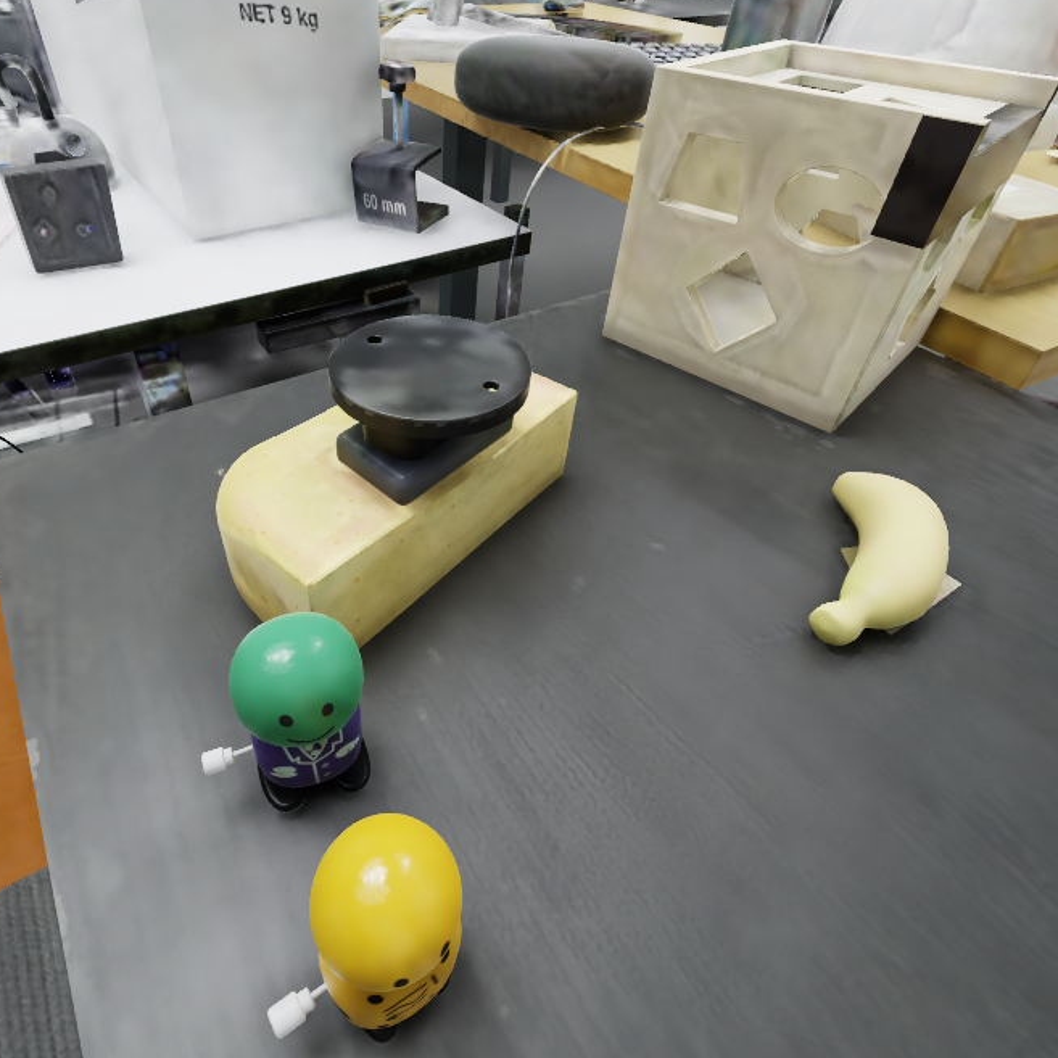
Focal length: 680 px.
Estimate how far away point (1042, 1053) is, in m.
0.159
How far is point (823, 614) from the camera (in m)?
0.239
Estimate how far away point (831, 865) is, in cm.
18.9
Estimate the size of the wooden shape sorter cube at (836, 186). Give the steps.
Real span ≈ 20.8 cm
Endpoints: (791, 417), (864, 49)
Apparent span = √((864 − 791)² + (417 − 49)²) = 375 px
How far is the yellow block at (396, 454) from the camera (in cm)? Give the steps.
Real span ≈ 12.8 cm
Endpoints: (239, 590), (521, 347)
Apparent span = √((521 − 239)² + (590 − 347)²) = 372 px
Depth = focal length × real span / apparent span = 680 × 12.8 / 372 = 23.4 cm
